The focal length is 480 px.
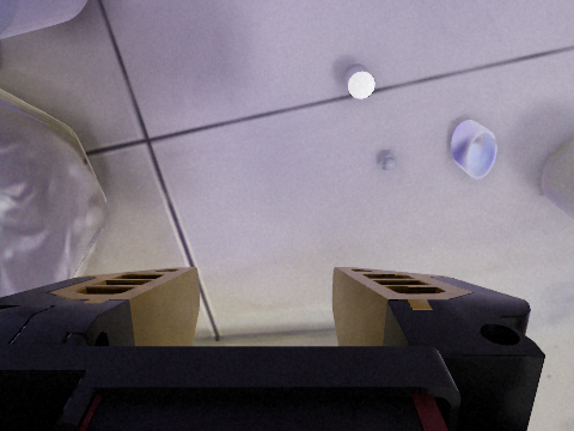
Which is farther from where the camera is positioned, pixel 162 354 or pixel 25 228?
pixel 25 228

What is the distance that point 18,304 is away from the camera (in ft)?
0.27

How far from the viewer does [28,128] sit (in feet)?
0.84

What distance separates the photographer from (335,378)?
2.39 inches

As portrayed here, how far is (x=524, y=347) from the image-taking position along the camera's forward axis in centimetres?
7.5

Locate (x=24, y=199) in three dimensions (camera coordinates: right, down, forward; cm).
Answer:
(-12.1, -0.7, 21.8)

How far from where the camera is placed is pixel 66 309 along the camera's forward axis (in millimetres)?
78

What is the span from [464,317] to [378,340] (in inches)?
0.76

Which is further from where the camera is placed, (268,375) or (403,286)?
(403,286)

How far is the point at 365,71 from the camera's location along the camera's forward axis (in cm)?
26.4

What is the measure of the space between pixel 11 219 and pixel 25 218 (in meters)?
0.01

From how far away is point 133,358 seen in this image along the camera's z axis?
0.210 feet

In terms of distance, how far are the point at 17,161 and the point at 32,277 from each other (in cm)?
5.6

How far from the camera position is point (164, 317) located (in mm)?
111

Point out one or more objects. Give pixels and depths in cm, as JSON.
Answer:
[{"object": "bottle cap", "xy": [476, 145], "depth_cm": 30.5}]

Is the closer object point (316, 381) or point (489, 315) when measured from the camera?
point (316, 381)

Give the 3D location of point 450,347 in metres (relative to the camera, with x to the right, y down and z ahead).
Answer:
(0.025, 0.021, 0.075)
